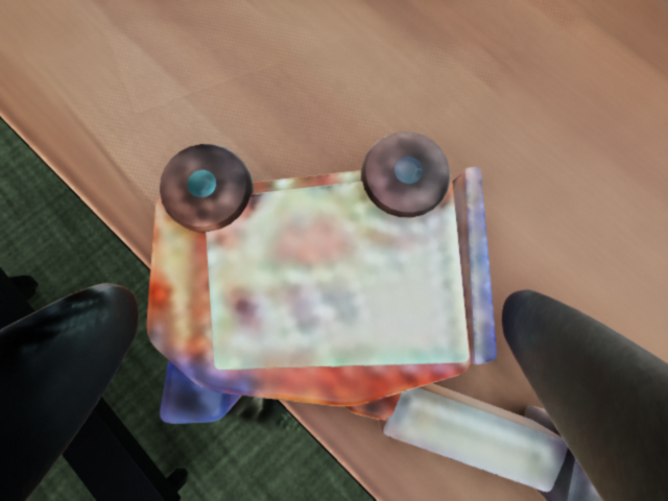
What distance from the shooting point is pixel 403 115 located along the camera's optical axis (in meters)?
0.129

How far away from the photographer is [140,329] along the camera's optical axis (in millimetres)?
560

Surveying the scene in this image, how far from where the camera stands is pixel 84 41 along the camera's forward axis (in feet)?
0.436

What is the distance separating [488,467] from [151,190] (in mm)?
136

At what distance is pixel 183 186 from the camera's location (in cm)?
7.9

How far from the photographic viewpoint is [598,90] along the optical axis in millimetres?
132

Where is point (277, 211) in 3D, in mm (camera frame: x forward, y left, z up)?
(82, 14, 9)

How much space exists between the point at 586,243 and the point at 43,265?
0.744 metres

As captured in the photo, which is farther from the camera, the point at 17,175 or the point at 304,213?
the point at 17,175

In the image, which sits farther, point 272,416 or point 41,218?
point 41,218

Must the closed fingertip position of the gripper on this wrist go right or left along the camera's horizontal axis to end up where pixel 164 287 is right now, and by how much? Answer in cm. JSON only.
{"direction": "left", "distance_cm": 4.0}

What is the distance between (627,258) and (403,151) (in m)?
0.100

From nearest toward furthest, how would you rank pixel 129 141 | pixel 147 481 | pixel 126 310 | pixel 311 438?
pixel 126 310
pixel 129 141
pixel 147 481
pixel 311 438

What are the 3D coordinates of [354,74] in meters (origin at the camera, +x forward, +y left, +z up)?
(0.132, -0.008, 0.069)

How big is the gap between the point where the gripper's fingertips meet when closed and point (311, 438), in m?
0.533

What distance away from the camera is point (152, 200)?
0.122m

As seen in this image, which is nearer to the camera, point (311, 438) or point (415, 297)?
point (415, 297)

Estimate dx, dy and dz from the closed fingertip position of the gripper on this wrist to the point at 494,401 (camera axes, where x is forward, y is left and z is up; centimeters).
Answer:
(2.5, -5.4, -3.7)

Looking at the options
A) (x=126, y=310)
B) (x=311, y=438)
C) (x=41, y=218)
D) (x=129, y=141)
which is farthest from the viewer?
(x=41, y=218)

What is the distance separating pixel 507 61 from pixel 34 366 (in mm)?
170

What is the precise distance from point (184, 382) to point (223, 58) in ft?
0.390

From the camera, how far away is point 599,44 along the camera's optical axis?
0.136 meters

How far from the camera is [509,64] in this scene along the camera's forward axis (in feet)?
0.440

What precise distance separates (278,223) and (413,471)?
9.0 cm

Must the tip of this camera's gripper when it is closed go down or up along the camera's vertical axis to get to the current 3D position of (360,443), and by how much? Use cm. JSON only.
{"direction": "down", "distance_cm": 4.9}

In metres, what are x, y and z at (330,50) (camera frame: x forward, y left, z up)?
(0.134, 0.001, 0.079)

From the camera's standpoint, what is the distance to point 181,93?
5.09 inches
